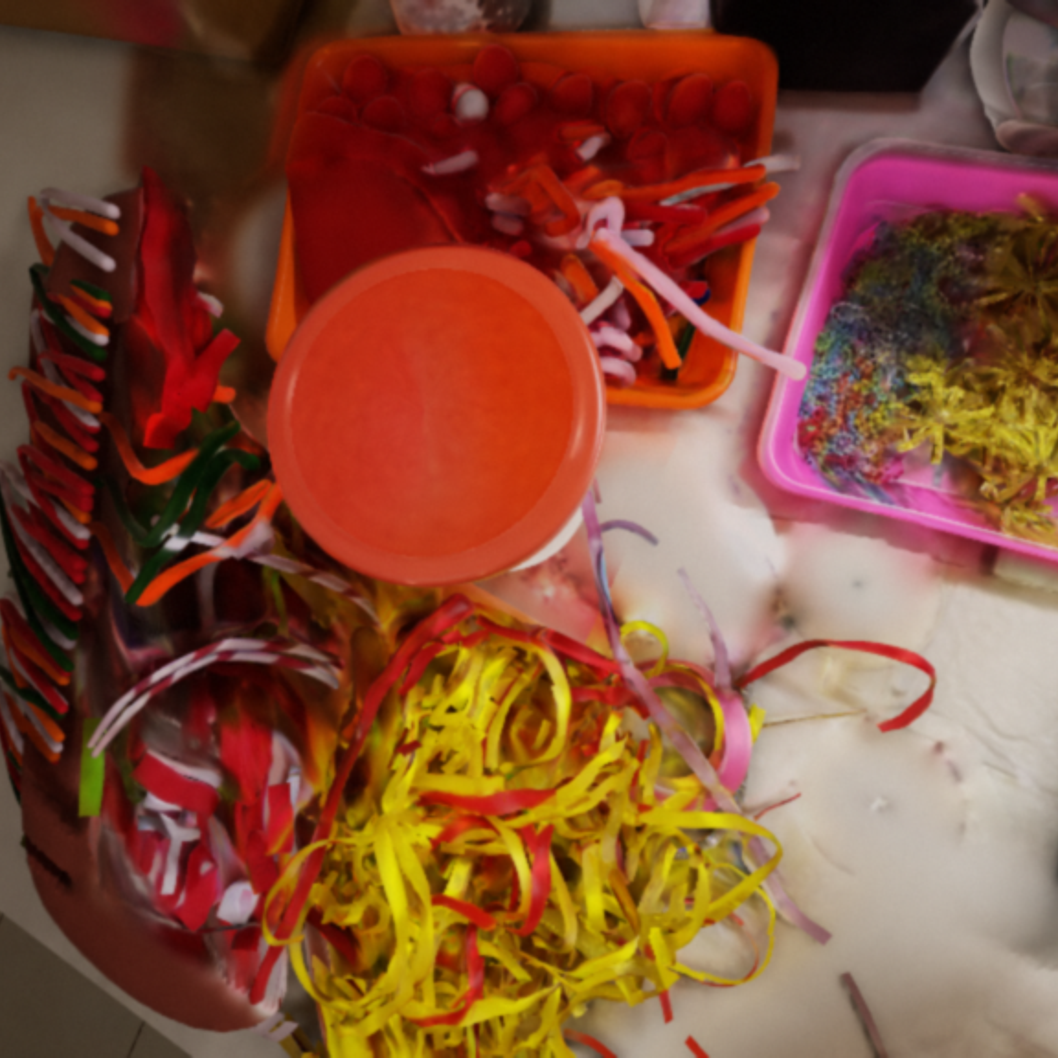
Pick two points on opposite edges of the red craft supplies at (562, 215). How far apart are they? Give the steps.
Physical size ~ 25.1 cm
Edges: (286, 176), (745, 242)
Size in the image = sqrt((745 - 286)**2 + (242 - 176)**2) = 464 px
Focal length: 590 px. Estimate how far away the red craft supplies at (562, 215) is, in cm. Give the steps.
Distance from the camera = focal length * physical size / size in the image = 590 * 25.1 / 464 = 31.9 cm
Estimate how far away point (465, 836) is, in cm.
23.3
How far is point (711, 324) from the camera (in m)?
0.267
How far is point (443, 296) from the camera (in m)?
0.173
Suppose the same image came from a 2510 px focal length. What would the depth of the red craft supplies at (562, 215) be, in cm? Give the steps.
Distance from the camera = focal length * physical size / size in the image = 2510 * 25.1 / 464 = 135.8 cm
